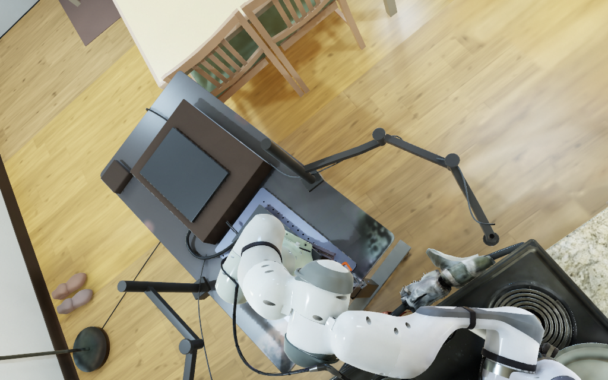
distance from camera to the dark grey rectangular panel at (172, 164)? 5.4ft
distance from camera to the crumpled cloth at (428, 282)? 4.4ft
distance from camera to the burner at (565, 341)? 3.7ft
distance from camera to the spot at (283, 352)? 4.7ft
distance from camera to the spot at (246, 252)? 3.3ft
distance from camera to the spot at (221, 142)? 5.2ft
